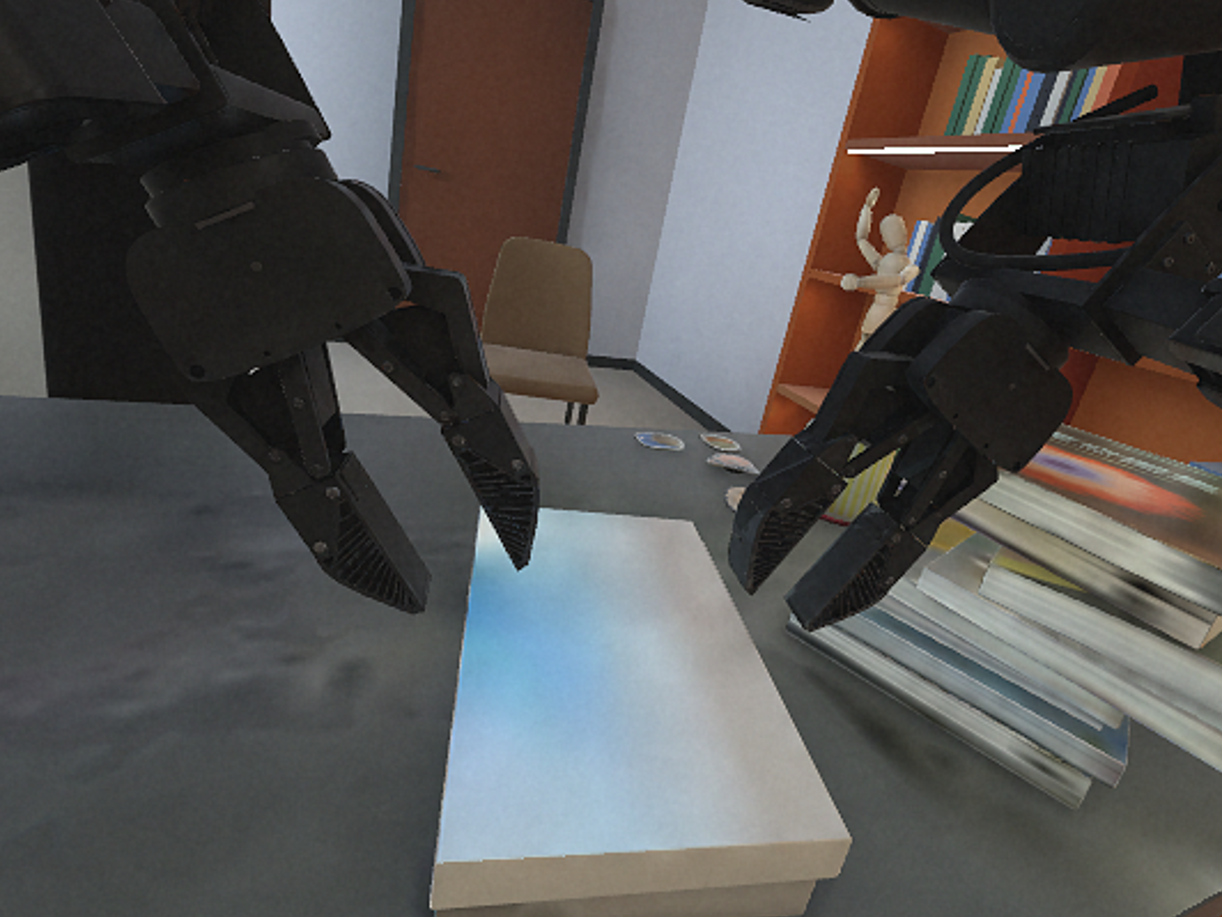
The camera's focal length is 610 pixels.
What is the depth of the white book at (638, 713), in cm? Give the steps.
Physical size ≈ 14.7 cm
Edges: (455, 707), (789, 718)
Size in pixels = √((789 - 455)² + (718 - 707)²) = 334 px
Depth = focal length × physical size / size in pixels = 610 × 14.7 / 334 = 26.8 cm
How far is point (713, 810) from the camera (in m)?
0.227
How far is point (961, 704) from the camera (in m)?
0.361
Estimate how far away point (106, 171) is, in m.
0.547
